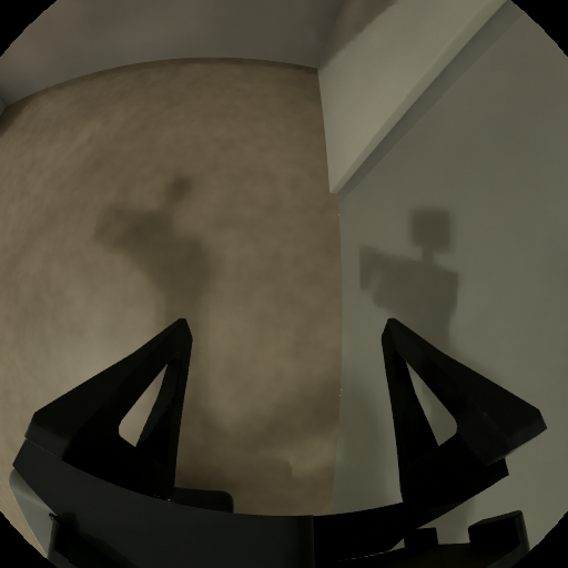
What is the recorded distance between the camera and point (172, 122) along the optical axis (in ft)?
1.635

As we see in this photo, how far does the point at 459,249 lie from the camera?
212 millimetres

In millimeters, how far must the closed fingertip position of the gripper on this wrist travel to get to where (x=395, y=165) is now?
332

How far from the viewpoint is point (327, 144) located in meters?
0.550

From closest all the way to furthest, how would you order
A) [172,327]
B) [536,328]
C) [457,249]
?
[172,327]
[536,328]
[457,249]

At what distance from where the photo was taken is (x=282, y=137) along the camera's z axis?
0.545 metres

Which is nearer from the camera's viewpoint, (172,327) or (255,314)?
(172,327)

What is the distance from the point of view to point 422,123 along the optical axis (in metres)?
0.246

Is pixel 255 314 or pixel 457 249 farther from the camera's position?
pixel 255 314

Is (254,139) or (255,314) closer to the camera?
(255,314)

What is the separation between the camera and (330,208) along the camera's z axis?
1.769ft

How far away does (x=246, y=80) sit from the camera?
1.827 ft

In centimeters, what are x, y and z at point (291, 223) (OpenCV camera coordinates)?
(1.5, -12.7, 51.6)

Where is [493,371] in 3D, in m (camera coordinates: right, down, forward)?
(0.186, 0.078, 0.159)

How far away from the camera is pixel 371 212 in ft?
1.311

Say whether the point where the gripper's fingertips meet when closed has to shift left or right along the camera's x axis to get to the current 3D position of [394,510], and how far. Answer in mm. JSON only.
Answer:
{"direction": "right", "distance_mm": 36}

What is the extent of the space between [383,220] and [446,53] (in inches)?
10.48

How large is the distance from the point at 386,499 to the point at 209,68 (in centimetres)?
110.4

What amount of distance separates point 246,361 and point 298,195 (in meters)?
0.364

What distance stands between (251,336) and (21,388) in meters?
0.630

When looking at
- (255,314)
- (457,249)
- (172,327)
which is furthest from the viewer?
(255,314)

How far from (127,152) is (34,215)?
304 millimetres

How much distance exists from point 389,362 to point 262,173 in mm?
515

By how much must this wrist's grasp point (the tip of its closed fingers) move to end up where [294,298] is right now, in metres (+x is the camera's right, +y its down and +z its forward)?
(0.019, 0.010, 0.388)

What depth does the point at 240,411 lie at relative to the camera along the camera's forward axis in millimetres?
445

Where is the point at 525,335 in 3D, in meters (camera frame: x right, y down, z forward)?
(0.193, 0.041, 0.131)

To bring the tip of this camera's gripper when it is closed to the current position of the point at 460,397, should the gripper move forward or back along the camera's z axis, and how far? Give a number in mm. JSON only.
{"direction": "back", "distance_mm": 56}
